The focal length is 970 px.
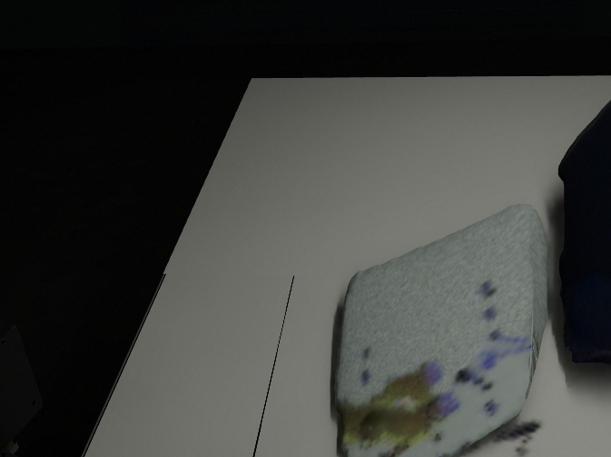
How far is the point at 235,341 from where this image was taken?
109.1 centimetres

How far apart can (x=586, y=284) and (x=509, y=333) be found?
100 millimetres

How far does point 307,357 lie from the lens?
41.62 inches

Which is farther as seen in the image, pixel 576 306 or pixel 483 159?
pixel 483 159

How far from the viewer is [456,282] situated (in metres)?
1.09

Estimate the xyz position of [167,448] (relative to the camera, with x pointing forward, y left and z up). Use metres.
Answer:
(0.939, 0.133, -0.212)

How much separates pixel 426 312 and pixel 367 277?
0.352 ft

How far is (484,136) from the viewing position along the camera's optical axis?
156.1 cm

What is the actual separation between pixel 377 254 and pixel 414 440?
0.38 m

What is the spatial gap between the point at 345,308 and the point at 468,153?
511 millimetres

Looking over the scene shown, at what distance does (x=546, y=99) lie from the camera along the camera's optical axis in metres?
1.69

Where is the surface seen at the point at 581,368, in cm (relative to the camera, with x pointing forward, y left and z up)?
(101.6, -28.9, -14.7)

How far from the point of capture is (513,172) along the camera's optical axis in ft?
4.72

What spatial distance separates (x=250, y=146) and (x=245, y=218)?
0.25 m

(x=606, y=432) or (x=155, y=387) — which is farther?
(x=155, y=387)

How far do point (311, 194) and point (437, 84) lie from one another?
48.8 cm

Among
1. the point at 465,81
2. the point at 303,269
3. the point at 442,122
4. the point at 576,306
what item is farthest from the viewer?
the point at 465,81

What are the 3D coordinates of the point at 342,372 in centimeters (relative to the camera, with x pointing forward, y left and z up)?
(99.3, -3.8, -14.7)

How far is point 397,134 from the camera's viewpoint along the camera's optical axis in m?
1.58

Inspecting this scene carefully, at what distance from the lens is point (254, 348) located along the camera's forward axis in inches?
42.40

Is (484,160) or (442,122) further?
(442,122)

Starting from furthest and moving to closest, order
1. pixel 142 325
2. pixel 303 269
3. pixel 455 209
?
pixel 455 209
pixel 303 269
pixel 142 325

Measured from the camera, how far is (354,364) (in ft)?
3.27
